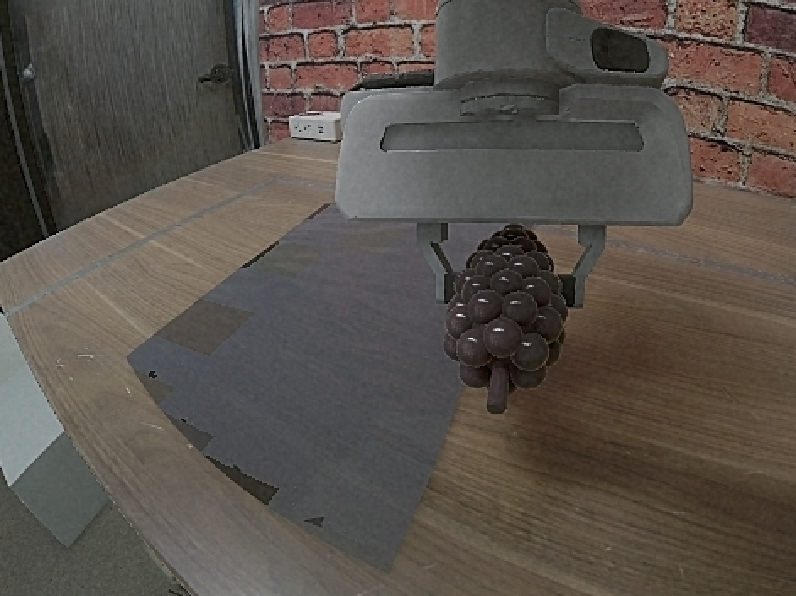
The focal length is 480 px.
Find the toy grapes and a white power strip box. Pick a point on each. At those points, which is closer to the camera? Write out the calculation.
Toy grapes: pixel (523, 303), depth ≈ 21.1 cm
White power strip box: pixel (305, 125), depth ≈ 93.3 cm
Comparison: 21.1 < 93.3
Closer to the camera: toy grapes
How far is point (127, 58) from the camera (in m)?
1.498
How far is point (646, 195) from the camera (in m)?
0.234
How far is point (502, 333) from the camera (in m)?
0.204
